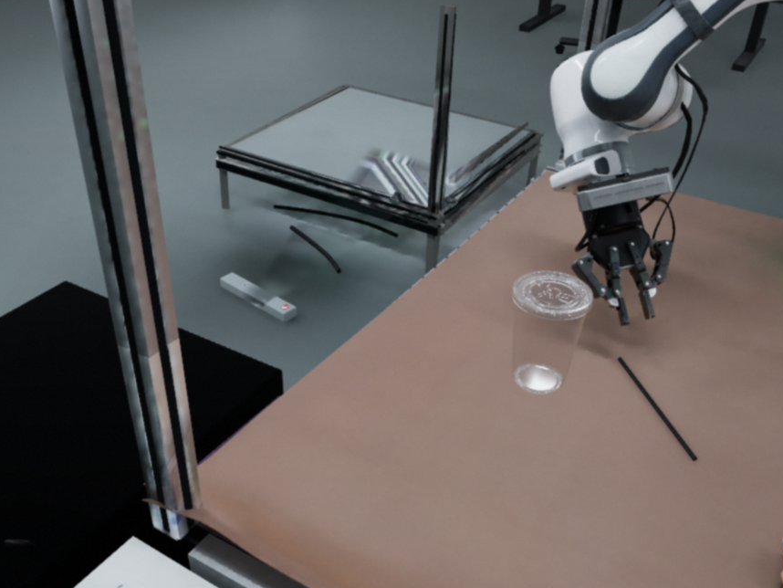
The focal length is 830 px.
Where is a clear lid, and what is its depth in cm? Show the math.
Pixel: (571, 296)
Edges: (512, 288), (592, 302)
Apparent size = sqrt((592 - 512)^2 + (302 - 288)^2) = 81 px
True size: about 9.9 cm
Distance from the camera = focal length * true size / apparent size = 830 * 9.9 / 81 = 101.4 cm
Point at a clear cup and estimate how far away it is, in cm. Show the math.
Pixel: (541, 367)
Edges: (513, 346), (573, 356)
Apparent size = sqrt((573 - 513)^2 + (356 - 346)^2) = 61 px
True size: about 7.8 cm
Distance from the camera = focal length * true size / apparent size = 830 * 7.8 / 61 = 106.1 cm
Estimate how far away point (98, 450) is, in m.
1.08
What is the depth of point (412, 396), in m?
1.09
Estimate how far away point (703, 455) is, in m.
1.02
